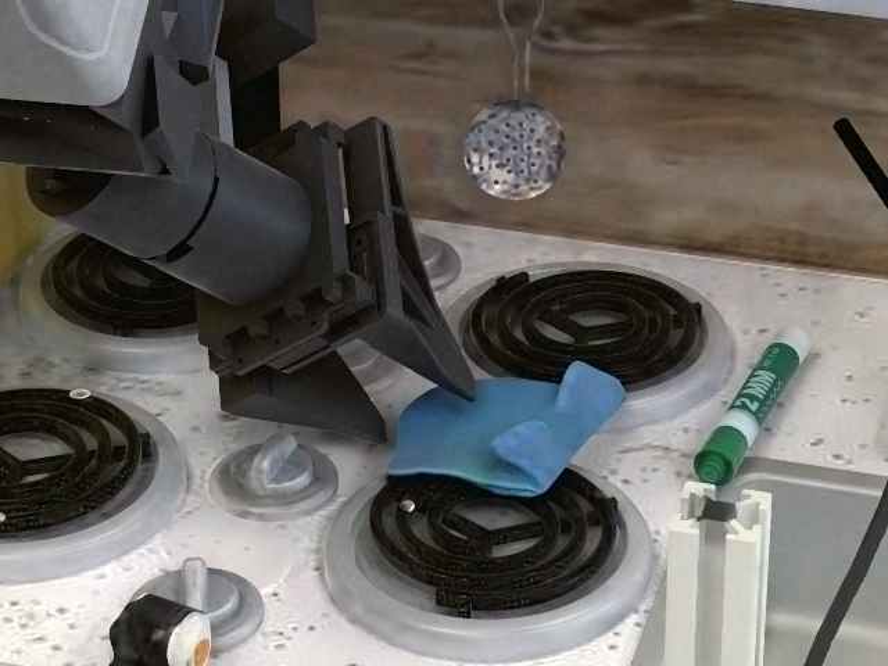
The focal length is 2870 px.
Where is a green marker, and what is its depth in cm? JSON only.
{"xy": [765, 391], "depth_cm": 124.7}
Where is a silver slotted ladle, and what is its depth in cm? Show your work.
Position in the image: (487, 126)
Opposite edges: (514, 35), (514, 199)
Size in the image = 199 - 35 = 164 px
Real size ≈ 7.9 cm
Distance from the camera = focal length * real size / size in the image = 2870 * 7.9 / 164 = 138.2 cm
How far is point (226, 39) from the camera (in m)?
1.181
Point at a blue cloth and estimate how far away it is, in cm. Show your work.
Position in the image: (509, 430)
Opposite edges: (392, 458), (607, 419)
Size in the image = sqrt((607 - 392)^2 + (458 - 419)^2) = 219 px
Real size ≈ 9.5 cm
Distance from the camera = focal length * real size / size in the image = 2870 * 9.5 / 219 = 124.5 cm
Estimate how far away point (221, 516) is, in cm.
119.6
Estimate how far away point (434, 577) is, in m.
1.131
